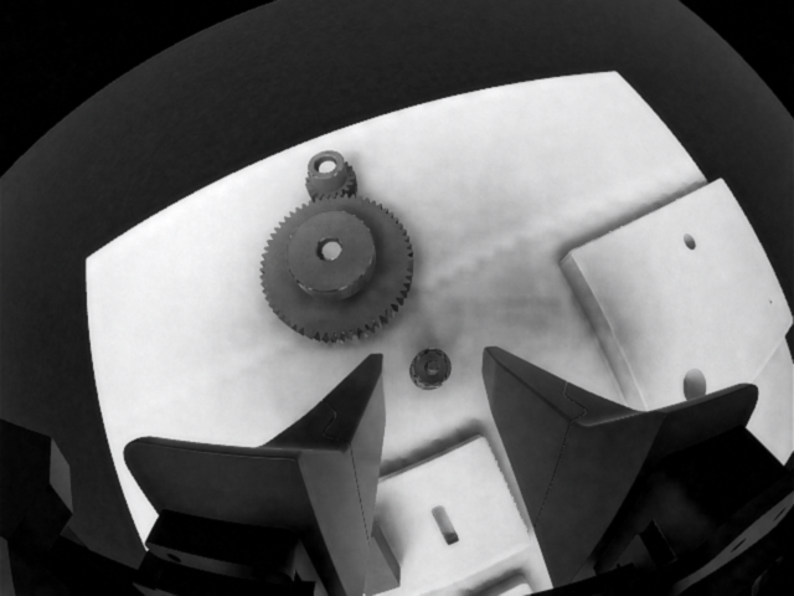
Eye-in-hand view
**Work out how far left or right the large grey gear at column 295, row 299 is from the claw.
(a) 50 millimetres right
(b) 50 millimetres left**
b

**What lateral correction lines the TCP up with the point at column 468, row 394?**
16 millimetres right

**Lateral offset direction of the point at column 243, row 425 relative to the TCP: left or right?
(a) right
(b) left**
b

**I'd like to know the vertical offset, gripper frame, from my fingers' line to the large grey gear at column 295, row 299.**
12 millimetres up

**Find the depth of the small grey gear at column 333, row 179.
(a) 139 millimetres
(b) 268 millimetres
(c) 72 millimetres**
a

**How far do you have to raise or lower the gripper, in its own frame, to point straight at the small grey gear at column 333, row 179?
(a) 57 millimetres down
(b) 57 millimetres up**
b

**Work out how far left or right the small grey gear at column 333, row 179 is from the claw.
(a) 37 millimetres right
(b) 37 millimetres left**
b

